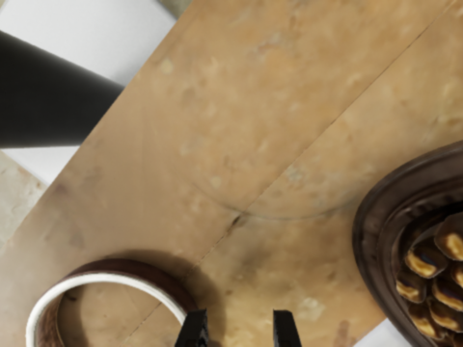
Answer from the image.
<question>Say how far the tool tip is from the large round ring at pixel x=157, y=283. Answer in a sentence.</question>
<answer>Distance from the claw tips to the large round ring is estimated at 4.6in.</answer>
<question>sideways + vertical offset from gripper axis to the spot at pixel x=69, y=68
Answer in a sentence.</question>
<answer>To aim the arm at the spot at pixel x=69, y=68, jog it 9.1in to the left and 7.3in up.</answer>
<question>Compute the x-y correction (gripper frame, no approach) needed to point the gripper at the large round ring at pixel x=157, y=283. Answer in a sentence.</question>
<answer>To line the gripper up with the large round ring at pixel x=157, y=283 in its own frame, it should move 3.1in to the left and 1.6in down.</answer>
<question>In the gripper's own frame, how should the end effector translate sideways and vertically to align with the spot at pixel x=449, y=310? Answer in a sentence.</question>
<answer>To line the gripper up with the spot at pixel x=449, y=310 in its own frame, it should move 5.2in to the right and 0.8in down.</answer>
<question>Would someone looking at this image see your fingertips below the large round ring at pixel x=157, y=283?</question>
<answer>Yes.</answer>
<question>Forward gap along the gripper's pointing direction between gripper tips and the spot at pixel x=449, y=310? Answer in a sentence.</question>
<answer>To be level with the spot at pixel x=449, y=310, the gripper must still advance 1.0in.</answer>
